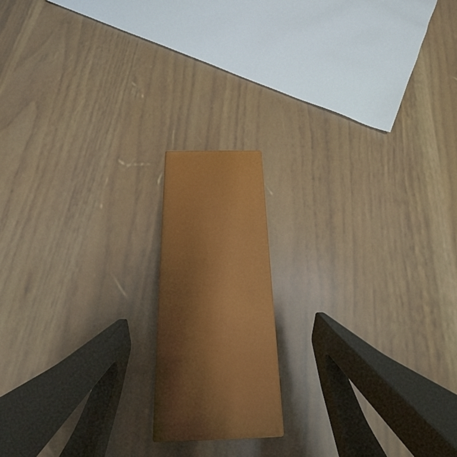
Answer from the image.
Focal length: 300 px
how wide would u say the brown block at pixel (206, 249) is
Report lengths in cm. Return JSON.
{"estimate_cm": 3.8}
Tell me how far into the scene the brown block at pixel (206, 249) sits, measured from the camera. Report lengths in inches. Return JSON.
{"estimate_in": 4.1}
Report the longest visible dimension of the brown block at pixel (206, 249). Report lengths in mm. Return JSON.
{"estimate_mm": 97}
